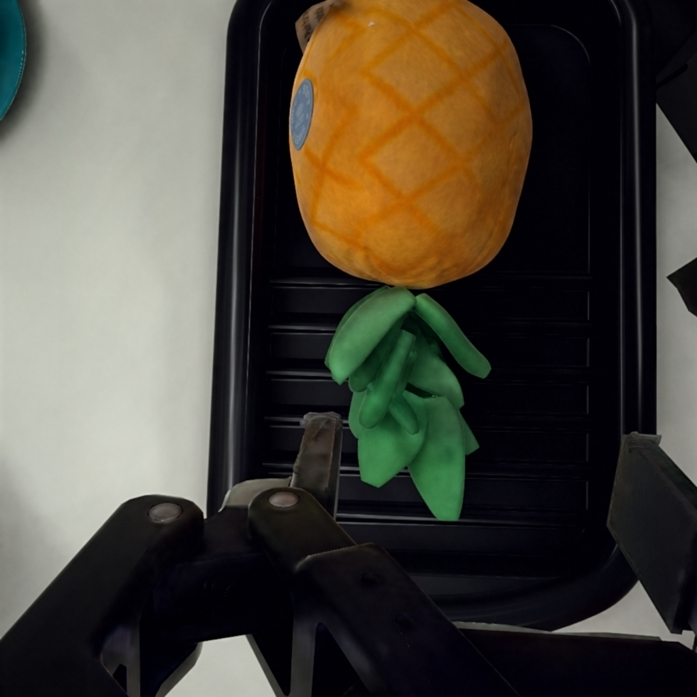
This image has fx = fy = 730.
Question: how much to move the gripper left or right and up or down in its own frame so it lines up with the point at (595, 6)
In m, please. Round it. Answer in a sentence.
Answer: Aligning the claw with the point at (595, 6) in the end effector's frame takes 0.06 m right and 0.12 m up.

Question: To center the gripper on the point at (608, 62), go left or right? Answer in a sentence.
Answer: Relative to my fingers, the point at (608, 62) is on my right.

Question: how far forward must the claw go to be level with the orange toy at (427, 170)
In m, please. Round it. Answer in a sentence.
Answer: The approach-axis offset between the TCP and the orange toy is 0.05 m.

